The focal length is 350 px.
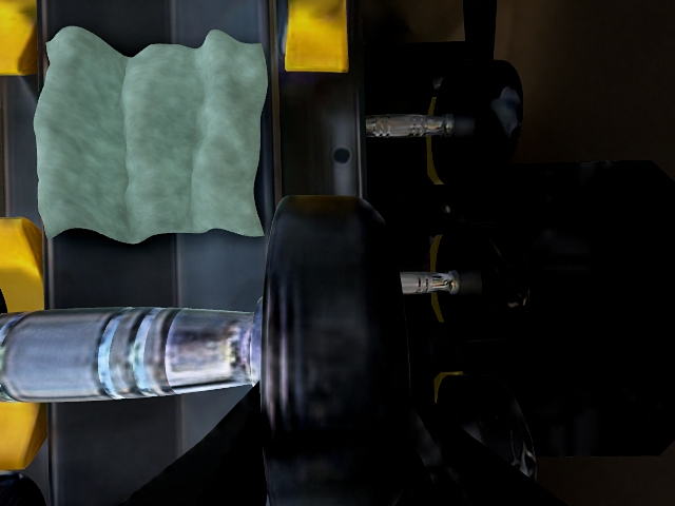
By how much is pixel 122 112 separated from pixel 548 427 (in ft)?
2.881

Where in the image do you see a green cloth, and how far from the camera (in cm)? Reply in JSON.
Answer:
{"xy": [156, 128], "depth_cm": 19.4}

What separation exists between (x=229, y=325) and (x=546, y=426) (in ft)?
2.716

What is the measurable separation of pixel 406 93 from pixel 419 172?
13.6 cm

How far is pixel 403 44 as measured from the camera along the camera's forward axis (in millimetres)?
623

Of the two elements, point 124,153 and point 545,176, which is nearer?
point 124,153

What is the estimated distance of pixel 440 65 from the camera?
0.622 meters

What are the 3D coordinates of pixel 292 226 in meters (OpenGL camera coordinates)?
(-0.012, 0.007, -0.095)

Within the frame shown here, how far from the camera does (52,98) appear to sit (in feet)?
0.591

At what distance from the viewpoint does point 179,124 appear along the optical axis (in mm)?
205

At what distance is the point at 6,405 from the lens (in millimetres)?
215

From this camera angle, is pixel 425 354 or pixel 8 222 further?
pixel 425 354

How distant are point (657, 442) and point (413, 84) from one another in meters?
0.858

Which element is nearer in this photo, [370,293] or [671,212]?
[370,293]

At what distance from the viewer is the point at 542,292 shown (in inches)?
24.71

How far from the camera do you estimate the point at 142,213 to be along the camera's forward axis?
19.8cm

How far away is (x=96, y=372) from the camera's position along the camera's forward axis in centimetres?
11.4

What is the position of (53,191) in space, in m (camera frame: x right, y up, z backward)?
(-0.143, 0.031, -0.177)
